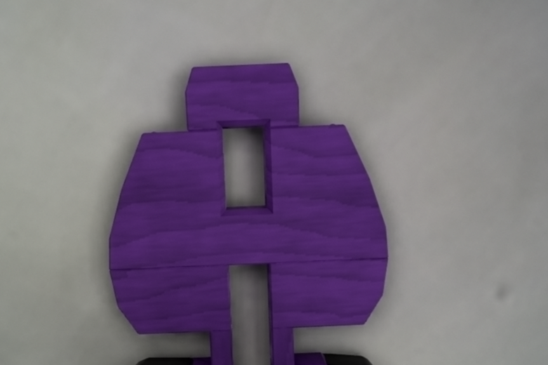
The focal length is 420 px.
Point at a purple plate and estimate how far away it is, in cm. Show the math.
Location: (188, 247)
Edges: (109, 256), (387, 244)
Apparent size = sqrt((387 - 109)^2 + (256 - 244)^2) = 278 px
Physical size ≈ 5.1 cm
Distance = focal length * physical size / apparent size = 420 * 5.1 / 278 = 7.7 cm
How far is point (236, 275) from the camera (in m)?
0.086
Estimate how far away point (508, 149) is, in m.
0.083
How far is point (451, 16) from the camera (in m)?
0.079
